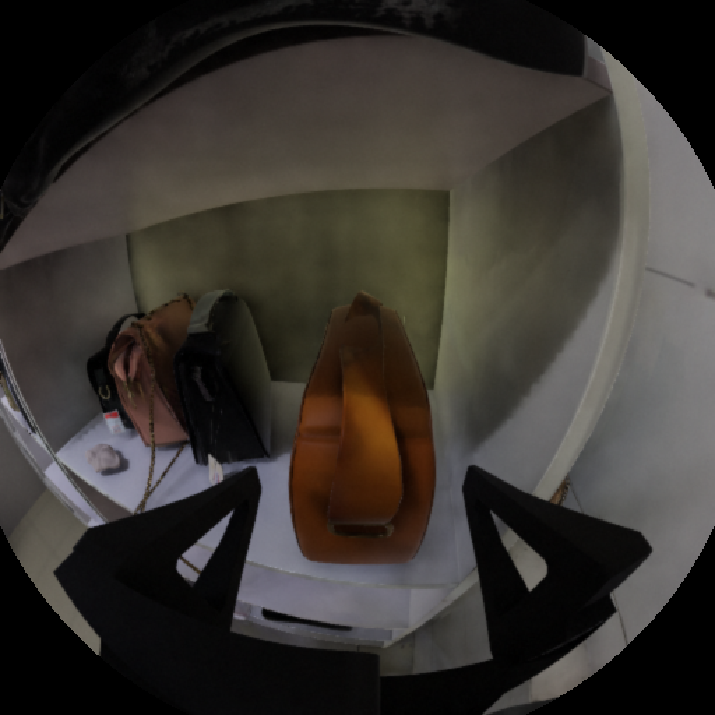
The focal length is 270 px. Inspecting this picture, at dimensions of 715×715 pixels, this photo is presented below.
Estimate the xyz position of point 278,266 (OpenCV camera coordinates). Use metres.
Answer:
(-0.121, -0.140, 0.390)

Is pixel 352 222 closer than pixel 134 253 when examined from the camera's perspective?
Yes

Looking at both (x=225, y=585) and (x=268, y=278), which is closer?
(x=225, y=585)

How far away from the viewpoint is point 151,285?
0.427 m

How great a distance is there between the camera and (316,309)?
41.4cm

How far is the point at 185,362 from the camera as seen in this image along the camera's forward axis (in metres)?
0.229

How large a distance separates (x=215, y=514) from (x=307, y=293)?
0.369 m

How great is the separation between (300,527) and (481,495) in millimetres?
117

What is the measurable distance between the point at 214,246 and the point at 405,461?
1.430ft

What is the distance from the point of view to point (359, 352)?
17.2cm

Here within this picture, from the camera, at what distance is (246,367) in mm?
301

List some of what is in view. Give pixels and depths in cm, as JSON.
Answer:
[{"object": "orange-brown bag", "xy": [369, 458], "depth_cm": 11.4}, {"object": "black handbag", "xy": [240, 381], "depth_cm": 26.9}]

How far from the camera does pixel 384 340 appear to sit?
194 millimetres

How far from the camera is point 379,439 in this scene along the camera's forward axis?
4.71 inches

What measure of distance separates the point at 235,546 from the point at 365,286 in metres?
0.362

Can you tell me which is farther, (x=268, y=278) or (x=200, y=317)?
(x=268, y=278)

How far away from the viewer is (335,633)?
47.7 centimetres

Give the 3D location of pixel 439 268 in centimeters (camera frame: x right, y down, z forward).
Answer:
(11.7, -12.7, 36.4)
